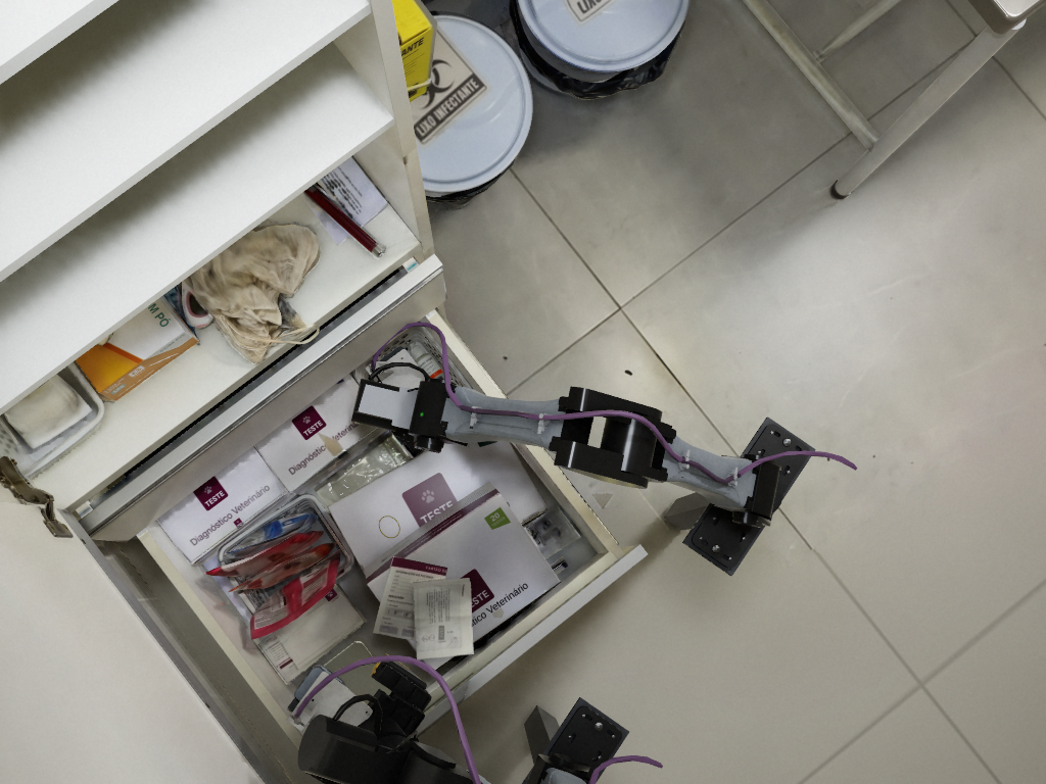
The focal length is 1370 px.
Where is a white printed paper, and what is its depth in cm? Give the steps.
Location: (439, 606)
Endpoints: (441, 580), (445, 657)
Size in the image = √((445 − 441)² + (657 − 580)²) = 77 px
Real size ≈ 10.4 cm
Distance from the camera = focal length × real size ÷ size in the image = 1370 × 10.4 ÷ 77 = 185.0 cm
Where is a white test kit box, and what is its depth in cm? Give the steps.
Location: (495, 566)
Endpoints: (423, 524), (496, 628)
Size in the image = √((496 − 423)² + (628 − 524)²) = 127 px
Real size ≈ 17.1 cm
Distance from the camera = focal length × real size ÷ size in the image = 1370 × 17.1 ÷ 127 = 184.5 cm
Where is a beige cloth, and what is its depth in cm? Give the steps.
Location: (254, 263)
Endpoints: (221, 329), (319, 257)
Size in the image = √((319 − 221)² + (329 − 257)²) = 122 px
Real size ≈ 13.9 cm
Distance from the camera = focal length × real size ÷ size in the image = 1370 × 13.9 ÷ 122 = 156.1 cm
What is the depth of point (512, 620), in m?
1.976
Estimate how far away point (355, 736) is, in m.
1.350
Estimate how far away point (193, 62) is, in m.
0.916
